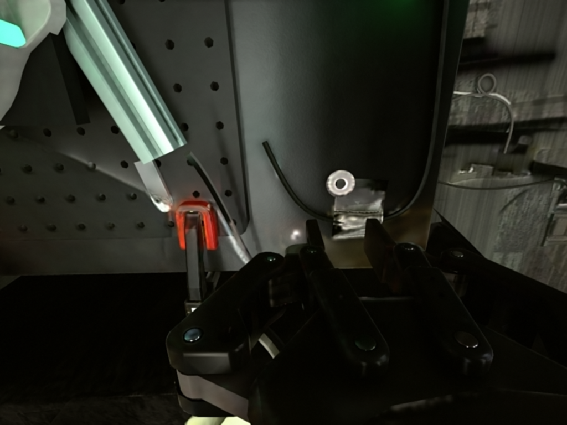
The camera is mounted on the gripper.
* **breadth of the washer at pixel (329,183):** 0.023 metres.
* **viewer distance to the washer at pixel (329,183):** 0.224 metres.
